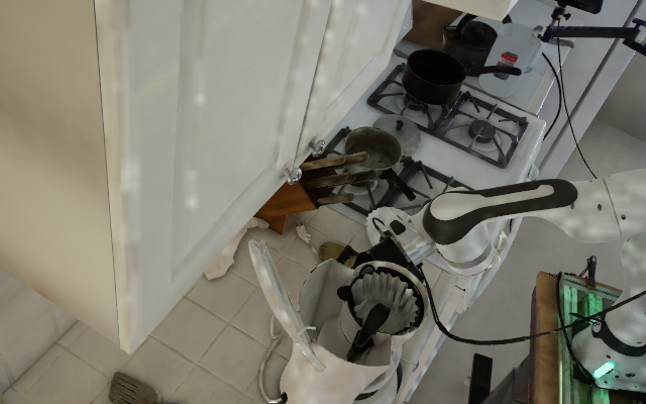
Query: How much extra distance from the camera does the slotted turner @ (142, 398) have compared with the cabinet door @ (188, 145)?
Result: I'd say 0.56 meters.
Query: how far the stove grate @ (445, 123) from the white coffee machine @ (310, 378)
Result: Straight line: 1.05 meters.
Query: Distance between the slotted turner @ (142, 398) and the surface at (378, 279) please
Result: About 0.49 meters, straight-line.
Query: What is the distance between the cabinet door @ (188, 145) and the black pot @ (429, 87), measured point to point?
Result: Roughly 1.36 meters in a straight line.
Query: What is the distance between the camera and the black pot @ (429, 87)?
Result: The depth is 1.85 meters.
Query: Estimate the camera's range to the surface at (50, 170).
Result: Its depth is about 0.56 meters.
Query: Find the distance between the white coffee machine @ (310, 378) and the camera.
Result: Estimated at 1.07 meters.
